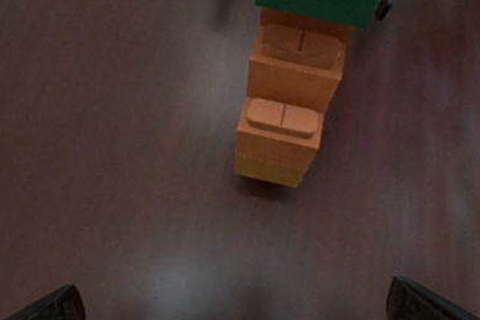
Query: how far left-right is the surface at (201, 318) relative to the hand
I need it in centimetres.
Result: left 1.7 cm
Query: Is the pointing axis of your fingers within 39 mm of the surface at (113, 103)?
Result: no
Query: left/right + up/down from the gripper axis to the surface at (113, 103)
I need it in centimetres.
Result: left 7.6 cm, up 3.2 cm
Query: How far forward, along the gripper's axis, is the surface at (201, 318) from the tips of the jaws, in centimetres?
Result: around 3.8 cm
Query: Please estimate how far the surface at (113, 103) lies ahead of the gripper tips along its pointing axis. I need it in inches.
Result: around 5.2 in
